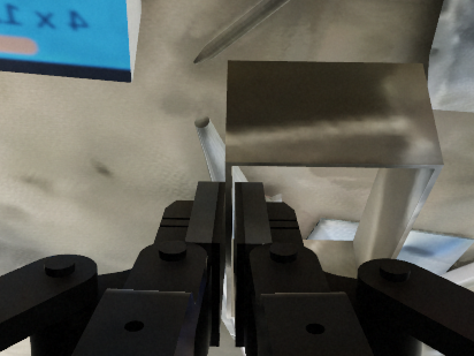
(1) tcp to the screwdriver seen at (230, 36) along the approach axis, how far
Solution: I'd say 73 mm.
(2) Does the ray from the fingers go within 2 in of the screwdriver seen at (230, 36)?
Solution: yep
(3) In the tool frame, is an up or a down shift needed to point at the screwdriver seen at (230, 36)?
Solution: Move the gripper up.
